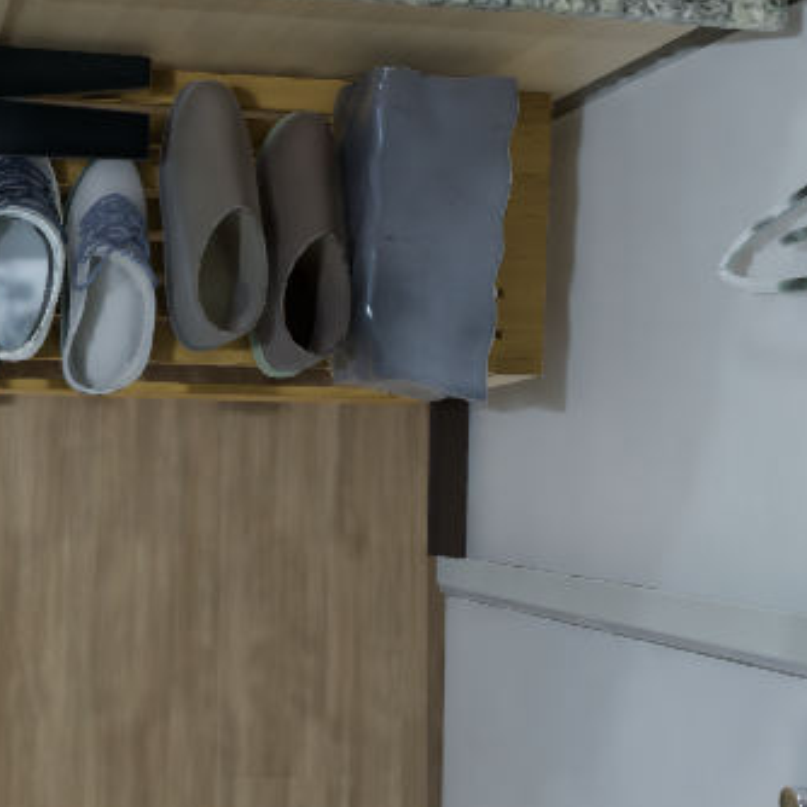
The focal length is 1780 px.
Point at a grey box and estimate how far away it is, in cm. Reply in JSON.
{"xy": [445, 230], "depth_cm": 149.8}
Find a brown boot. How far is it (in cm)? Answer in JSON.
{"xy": [230, 286], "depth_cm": 160.1}
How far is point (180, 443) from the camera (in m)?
2.047
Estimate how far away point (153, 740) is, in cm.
199.5
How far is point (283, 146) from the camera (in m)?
1.574
